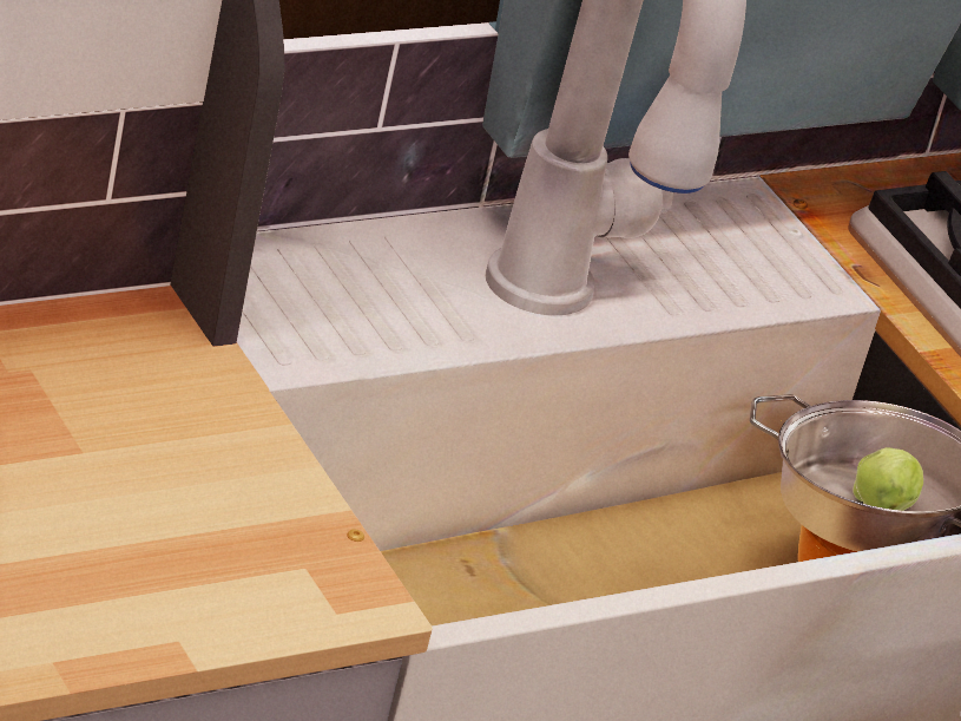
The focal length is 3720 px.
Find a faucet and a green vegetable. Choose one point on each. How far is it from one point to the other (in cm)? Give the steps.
Faucet: at (680, 113), depth ~ 151.6 cm
Green vegetable: at (882, 471), depth ~ 166.6 cm
Difference across the image ~ 17.4 cm
Depth difference = 166.6 - 151.6 = 15.0 cm
Distance = sqrt(difference across the image**2 + depth difference**2) = sqrt(17.4**2 + 15.0**2) = 23.0 cm
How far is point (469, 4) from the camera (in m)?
1.865
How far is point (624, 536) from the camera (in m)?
1.730
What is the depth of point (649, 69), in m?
1.695
